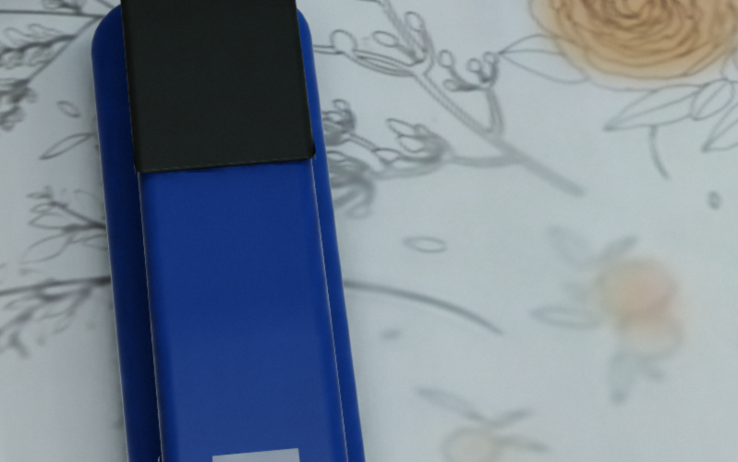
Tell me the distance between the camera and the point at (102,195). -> 17.7 inches.
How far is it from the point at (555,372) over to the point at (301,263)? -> 2.5 inches.
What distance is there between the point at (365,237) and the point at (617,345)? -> 1.8 inches.
